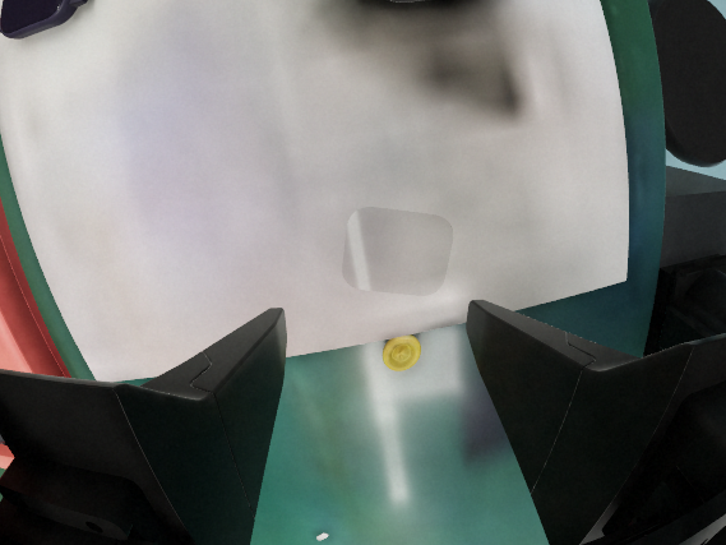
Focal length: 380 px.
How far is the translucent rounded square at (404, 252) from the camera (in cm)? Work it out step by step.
Actual size ≈ 4.4 cm
Edges: (344, 245), (448, 258)
Apparent size = √((448 - 344)² + (258 - 245)²) = 105 px
Distance from the camera = focal length × actual size / apparent size = 380 × 4.4 / 105 = 15.9 cm
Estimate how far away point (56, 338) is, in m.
0.18
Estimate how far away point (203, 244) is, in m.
0.15
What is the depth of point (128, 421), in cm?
3.4
